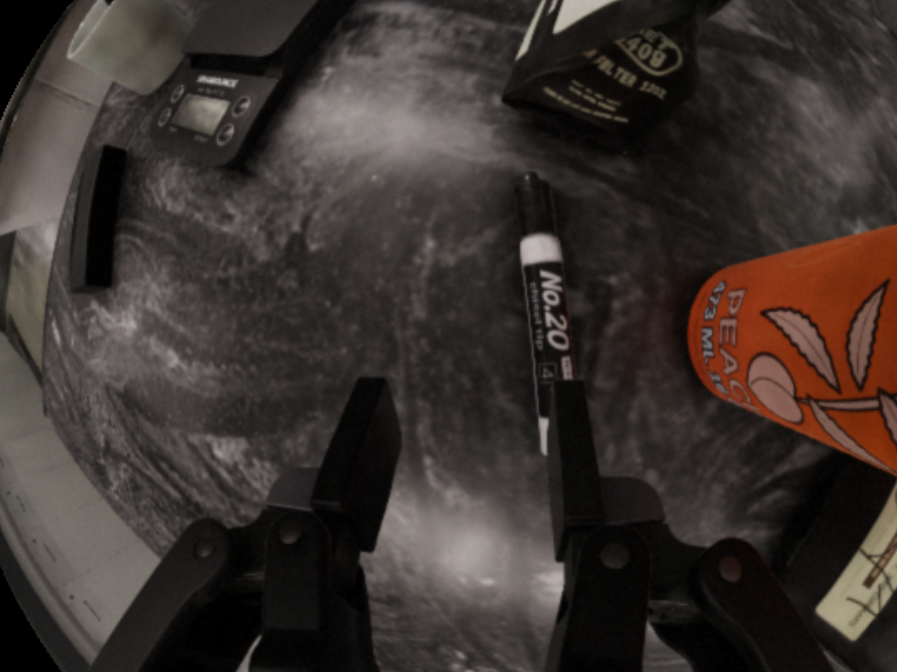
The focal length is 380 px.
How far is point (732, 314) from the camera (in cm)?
11.7
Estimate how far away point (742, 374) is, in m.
0.112
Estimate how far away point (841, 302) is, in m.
0.064
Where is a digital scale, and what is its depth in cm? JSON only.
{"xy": [214, 104], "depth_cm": 15.9}
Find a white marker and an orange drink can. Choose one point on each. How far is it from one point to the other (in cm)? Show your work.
White marker: pixel (546, 346), depth ~ 15.3 cm
Orange drink can: pixel (896, 391), depth ~ 4.5 cm
Gap in the image plane ~ 6.0 cm
Depth gap = 15.3 - 4.5 = 10.8 cm
Distance = sqrt(gap in the image plane**2 + depth gap**2) = sqrt(6.0**2 + 10.8**2) = 12.4 cm
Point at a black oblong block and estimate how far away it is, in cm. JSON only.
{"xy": [95, 275], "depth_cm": 16.7}
